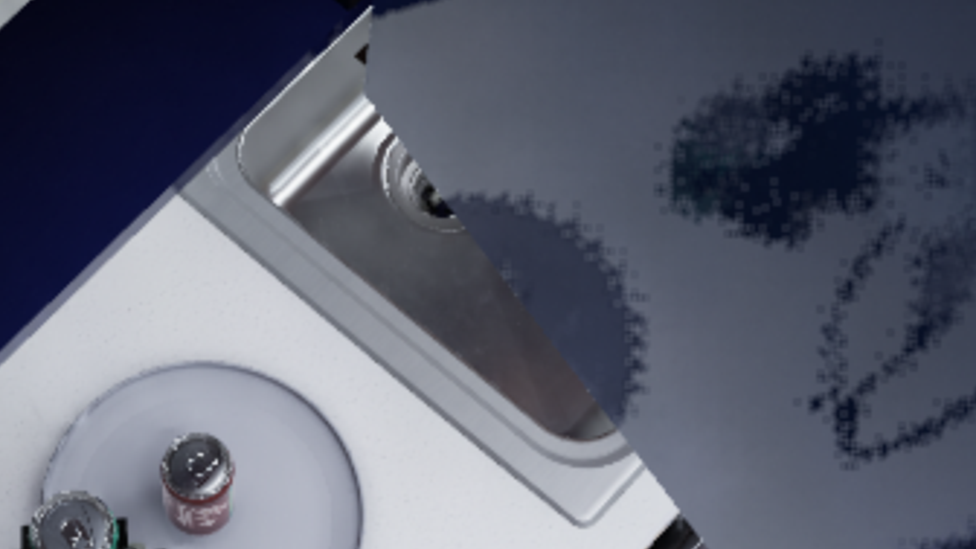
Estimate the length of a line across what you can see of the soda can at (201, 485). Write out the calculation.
Physical size ≈ 5.5 cm
Edge pixels: (163, 485), (234, 485)
Size in pixels = 234 − 163 = 71 px
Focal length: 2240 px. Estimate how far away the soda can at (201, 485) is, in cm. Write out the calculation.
Depth = focal length × physical size ÷ size in pixels = 2240 × 5.5 ÷ 71 = 173.5 cm
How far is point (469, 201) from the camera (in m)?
1.27
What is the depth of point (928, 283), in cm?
85.1
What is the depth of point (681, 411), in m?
1.15
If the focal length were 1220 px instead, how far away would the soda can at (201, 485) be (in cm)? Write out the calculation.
Depth = focal length × physical size ÷ size in pixels = 1220 × 5.5 ÷ 71 = 94.5 cm
